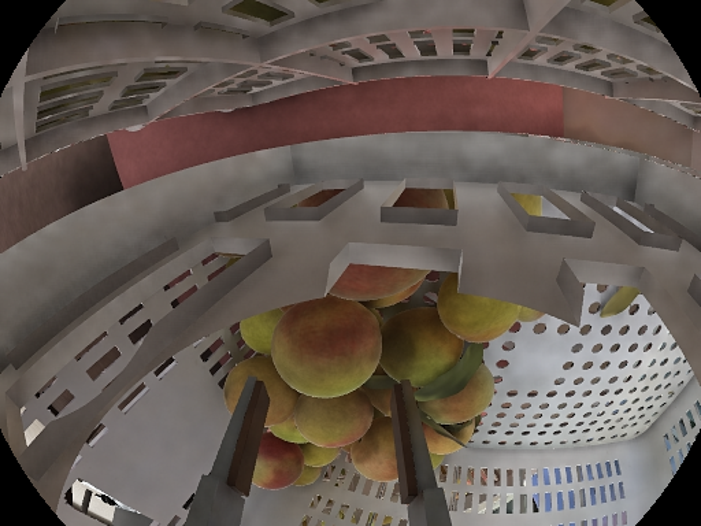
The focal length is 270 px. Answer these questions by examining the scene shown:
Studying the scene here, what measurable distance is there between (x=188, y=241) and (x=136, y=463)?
203mm

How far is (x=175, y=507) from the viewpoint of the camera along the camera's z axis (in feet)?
0.395

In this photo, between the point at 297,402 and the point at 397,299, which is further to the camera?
the point at 297,402

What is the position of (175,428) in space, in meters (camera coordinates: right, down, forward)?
(-0.131, 0.124, 0.143)

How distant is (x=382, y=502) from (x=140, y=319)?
292mm

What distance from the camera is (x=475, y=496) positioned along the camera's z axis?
0.190 meters

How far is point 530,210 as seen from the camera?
86 millimetres

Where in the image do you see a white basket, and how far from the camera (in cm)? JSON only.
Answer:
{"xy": [147, 244], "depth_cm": 2.8}

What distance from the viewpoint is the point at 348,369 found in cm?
10.5

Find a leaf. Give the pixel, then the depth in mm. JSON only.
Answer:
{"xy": [438, 386], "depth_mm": 143}

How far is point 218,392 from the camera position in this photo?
0.186 m

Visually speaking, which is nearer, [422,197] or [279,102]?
[422,197]

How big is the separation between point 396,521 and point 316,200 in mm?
314

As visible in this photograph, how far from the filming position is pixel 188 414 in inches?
6.13

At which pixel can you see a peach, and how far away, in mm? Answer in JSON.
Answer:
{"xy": [311, 352], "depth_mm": 102}

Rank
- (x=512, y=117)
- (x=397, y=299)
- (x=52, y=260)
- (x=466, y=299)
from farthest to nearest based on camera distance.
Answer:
(x=512, y=117), (x=397, y=299), (x=466, y=299), (x=52, y=260)

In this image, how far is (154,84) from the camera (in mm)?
69

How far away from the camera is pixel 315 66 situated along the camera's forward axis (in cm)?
9.7

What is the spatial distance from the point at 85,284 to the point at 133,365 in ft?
0.065

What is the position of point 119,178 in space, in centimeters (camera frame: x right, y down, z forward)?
(-20.1, -7.3, 16.3)
